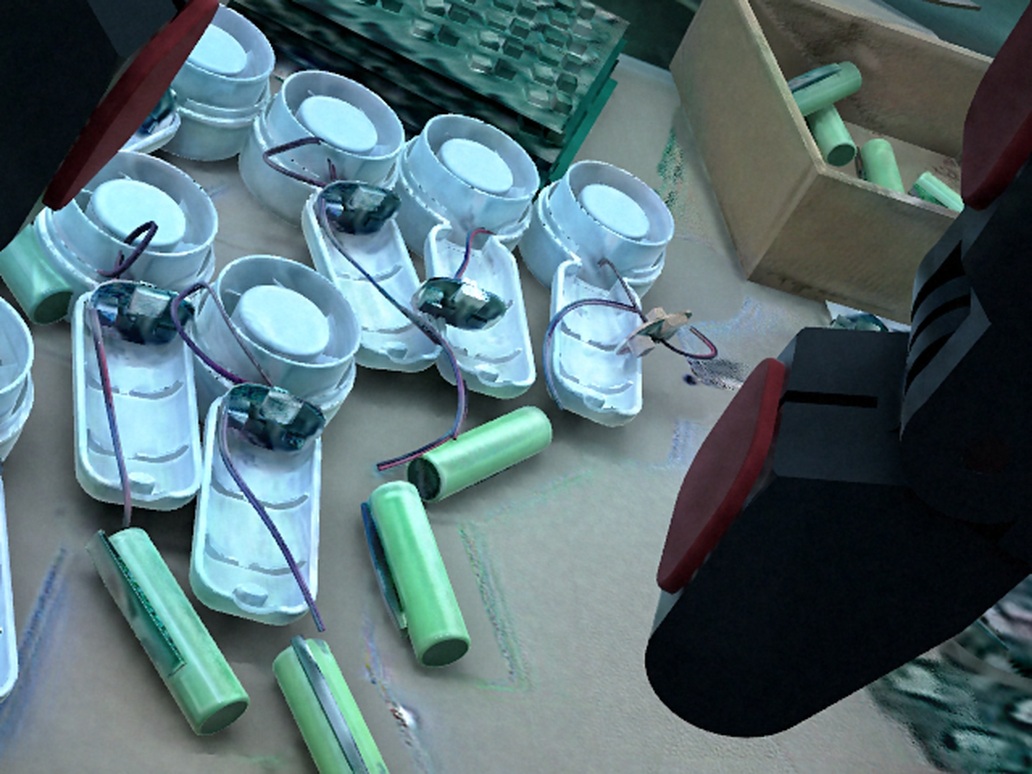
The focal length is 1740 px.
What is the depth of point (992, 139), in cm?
20.5
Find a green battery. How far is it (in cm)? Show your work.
Position in the image: (331, 718)
Edges: (298, 726), (353, 699)
Span in the image = √((353 − 298)² + (726 − 699)²) = 61 px
True span ≈ 1.4 cm
Depth = focal length × true span ÷ span in the image = 1740 × 1.4 ÷ 61 = 39.9 cm
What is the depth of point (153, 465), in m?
0.423
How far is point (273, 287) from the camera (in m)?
0.459
